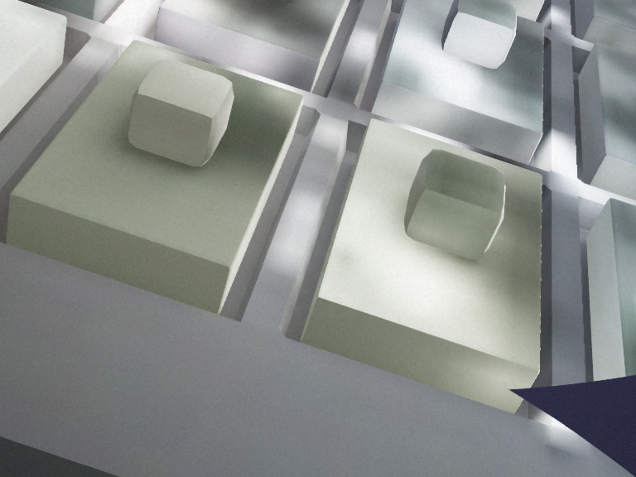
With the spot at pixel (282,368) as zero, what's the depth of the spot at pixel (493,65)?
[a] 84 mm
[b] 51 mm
[a] 84 mm
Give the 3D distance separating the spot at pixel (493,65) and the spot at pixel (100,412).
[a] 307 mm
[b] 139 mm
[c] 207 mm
[b] 139 mm
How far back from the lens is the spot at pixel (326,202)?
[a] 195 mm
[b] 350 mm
[a] 195 mm
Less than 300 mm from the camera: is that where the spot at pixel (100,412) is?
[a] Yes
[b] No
[a] Yes
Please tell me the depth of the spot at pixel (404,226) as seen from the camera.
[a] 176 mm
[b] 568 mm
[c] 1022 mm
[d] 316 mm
[a] 176 mm
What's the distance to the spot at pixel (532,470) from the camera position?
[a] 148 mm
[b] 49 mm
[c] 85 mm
[a] 148 mm
